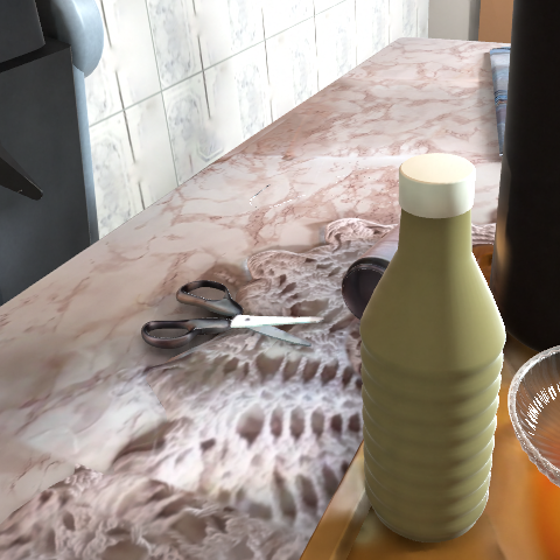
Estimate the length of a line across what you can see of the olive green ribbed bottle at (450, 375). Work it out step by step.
True size ≈ 5.8 cm
Opposite edges: (361, 375), (500, 375)
Apparent size = 500 − 361 = 139 px
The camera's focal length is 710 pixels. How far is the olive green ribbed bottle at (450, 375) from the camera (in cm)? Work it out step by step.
Depth = focal length × true size ÷ apparent size = 710 × 5.8 ÷ 139 = 29.6 cm
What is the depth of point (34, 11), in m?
0.739
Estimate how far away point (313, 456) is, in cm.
39.7
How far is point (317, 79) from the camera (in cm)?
233.9
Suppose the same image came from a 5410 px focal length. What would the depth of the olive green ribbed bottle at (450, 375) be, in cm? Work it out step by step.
Depth = focal length × true size ÷ apparent size = 5410 × 5.8 ÷ 139 = 225.7 cm
